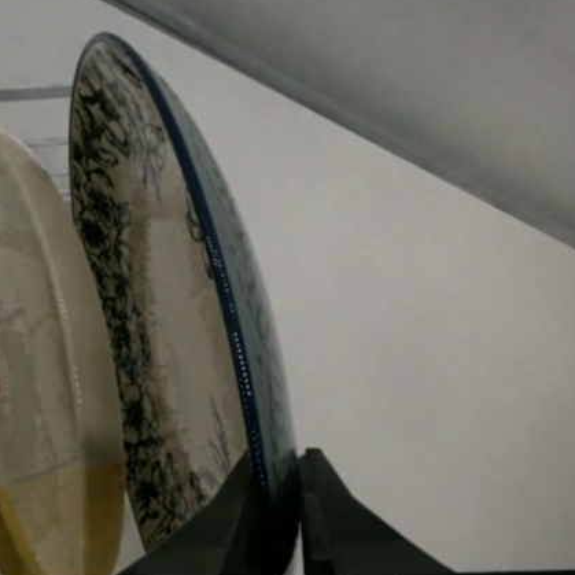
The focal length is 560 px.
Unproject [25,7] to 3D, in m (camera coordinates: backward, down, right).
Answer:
(-0.445, -0.212, -0.199)

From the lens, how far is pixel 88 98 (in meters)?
0.212

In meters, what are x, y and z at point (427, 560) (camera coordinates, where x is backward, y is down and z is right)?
(-0.072, 0.037, 0.019)

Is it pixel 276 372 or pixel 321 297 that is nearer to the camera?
pixel 276 372

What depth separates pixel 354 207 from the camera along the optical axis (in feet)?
1.628

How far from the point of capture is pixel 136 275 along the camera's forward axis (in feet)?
0.828

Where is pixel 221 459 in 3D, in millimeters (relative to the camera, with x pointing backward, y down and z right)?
(-181, 56, -21)

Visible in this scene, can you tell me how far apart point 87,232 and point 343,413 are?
0.826ft

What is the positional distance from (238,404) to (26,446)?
122 millimetres

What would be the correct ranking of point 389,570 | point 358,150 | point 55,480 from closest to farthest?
1. point 389,570
2. point 55,480
3. point 358,150

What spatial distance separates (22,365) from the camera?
222 millimetres

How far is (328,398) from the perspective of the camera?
43.9cm

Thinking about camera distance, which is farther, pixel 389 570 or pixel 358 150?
pixel 358 150

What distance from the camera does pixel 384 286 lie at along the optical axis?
0.485 meters

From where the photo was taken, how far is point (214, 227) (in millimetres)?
111

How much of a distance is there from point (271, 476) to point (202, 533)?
24mm

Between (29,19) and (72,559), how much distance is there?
404mm

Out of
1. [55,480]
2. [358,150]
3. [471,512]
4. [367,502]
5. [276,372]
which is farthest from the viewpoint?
[358,150]

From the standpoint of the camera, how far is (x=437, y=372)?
0.479 metres

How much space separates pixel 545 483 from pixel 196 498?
38.6cm

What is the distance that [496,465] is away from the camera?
0.473 m

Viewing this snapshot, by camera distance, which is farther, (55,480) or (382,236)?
(382,236)

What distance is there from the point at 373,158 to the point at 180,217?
0.369 meters
